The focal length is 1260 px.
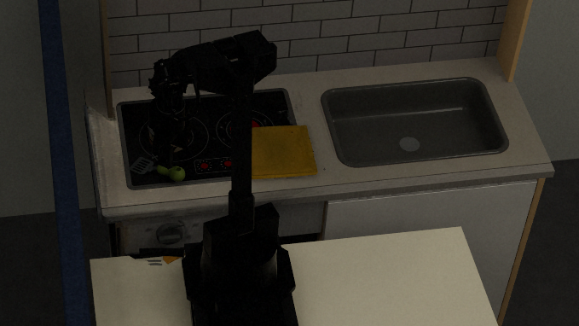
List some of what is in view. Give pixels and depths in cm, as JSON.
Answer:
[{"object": "spatula", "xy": [175, 172], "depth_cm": 193.4}, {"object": "yellow cloth", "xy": [274, 144], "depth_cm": 201.0}]

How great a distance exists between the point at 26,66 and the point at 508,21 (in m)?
1.000

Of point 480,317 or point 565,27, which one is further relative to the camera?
point 565,27

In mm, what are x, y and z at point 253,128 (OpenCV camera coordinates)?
(-58, -56, 2034)

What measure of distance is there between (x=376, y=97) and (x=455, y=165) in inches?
8.21

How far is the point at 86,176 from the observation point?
2808 mm

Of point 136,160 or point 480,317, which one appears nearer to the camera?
point 480,317

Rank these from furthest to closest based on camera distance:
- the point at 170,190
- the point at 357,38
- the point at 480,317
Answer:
the point at 357,38 → the point at 170,190 → the point at 480,317

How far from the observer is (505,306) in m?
2.270

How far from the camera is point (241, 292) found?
5.593ft

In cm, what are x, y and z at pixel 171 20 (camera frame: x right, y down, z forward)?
(-18.8, -22.8, 200.6)

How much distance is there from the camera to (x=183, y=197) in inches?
75.97

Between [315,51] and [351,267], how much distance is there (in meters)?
0.433

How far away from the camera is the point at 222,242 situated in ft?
5.508

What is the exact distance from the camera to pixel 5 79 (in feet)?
8.404

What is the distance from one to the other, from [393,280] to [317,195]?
19.6cm

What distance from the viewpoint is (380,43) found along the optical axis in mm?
2130

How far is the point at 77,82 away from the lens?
8.540 ft
